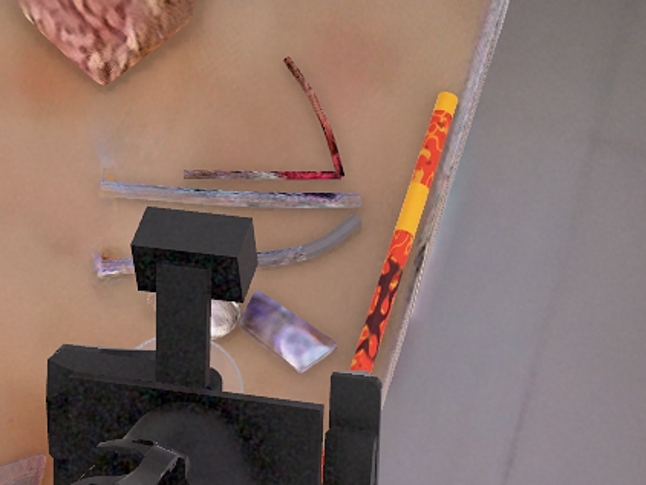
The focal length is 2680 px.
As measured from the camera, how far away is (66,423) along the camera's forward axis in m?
1.08

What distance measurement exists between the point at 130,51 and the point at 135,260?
74.2 cm

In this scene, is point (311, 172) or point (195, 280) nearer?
point (195, 280)

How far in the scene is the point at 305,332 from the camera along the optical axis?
165.4 cm

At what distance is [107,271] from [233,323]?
8.9 centimetres

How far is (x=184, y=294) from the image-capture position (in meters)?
1.01

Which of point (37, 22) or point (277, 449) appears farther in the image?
point (37, 22)

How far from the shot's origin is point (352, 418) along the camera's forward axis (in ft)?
3.46

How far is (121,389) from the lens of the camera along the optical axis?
1044mm

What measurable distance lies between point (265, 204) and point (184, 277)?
0.69 metres

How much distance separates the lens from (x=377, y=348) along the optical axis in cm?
164.6

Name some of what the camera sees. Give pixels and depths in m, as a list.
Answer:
- thin bent rod (199, 173): 1.710 m

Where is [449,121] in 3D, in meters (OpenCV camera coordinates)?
(0.081, -0.078, 1.726)

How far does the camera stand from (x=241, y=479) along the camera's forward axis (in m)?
1.02

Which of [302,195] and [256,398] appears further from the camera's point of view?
[302,195]

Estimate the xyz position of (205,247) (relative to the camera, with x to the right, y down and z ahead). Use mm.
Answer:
(-44, 2, 1005)

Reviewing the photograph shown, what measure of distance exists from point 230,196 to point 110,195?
77mm

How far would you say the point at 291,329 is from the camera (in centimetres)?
165.4
